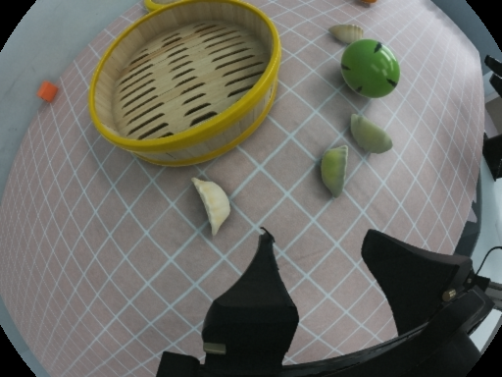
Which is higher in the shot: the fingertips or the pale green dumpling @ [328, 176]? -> The pale green dumpling @ [328, 176]
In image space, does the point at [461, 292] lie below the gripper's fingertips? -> Yes
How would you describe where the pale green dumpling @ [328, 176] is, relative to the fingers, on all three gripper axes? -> Right: 3.4cm, up: 2.4cm, forward: 8.2cm
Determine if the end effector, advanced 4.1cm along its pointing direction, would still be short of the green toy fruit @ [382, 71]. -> Yes
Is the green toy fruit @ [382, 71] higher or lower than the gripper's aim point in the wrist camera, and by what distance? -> Up: 14.0cm
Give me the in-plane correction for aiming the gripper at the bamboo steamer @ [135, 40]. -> Left: 20.0cm, up: 20.5cm
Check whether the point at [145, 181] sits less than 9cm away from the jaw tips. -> No
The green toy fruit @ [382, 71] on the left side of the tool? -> No
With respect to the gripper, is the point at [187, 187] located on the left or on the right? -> Left
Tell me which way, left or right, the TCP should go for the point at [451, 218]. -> Right
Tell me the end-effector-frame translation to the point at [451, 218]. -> Right: 27.2cm, down: 3.5cm, forward: 6.6cm
